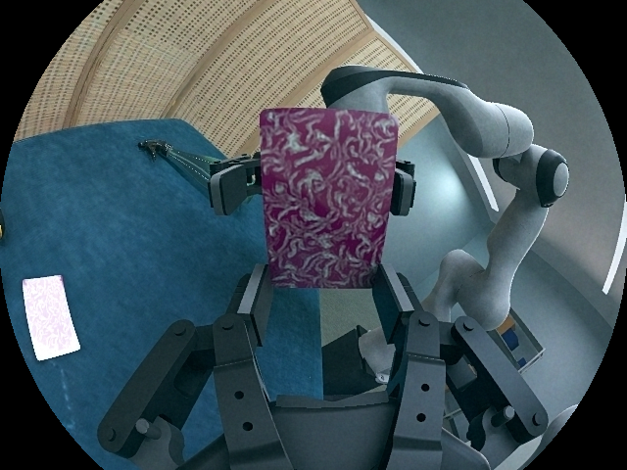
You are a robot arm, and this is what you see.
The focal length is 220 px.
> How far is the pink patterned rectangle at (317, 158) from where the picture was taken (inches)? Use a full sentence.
Along the camera's viewing axis, the pink patterned rectangle at (317, 158) is 3.3 in out.
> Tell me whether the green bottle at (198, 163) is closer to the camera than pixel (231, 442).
No
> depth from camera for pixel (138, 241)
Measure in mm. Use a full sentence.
Relative to the camera, pixel (138, 241) sits at a depth of 249 mm.
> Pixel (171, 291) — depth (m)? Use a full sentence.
Pixel (171, 291) is at a depth of 0.251 m.
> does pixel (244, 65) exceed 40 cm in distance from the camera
Yes
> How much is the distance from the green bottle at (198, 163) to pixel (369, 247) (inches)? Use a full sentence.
The estimated distance from pixel (369, 247) to the green bottle at (198, 163) is 18.8 in.
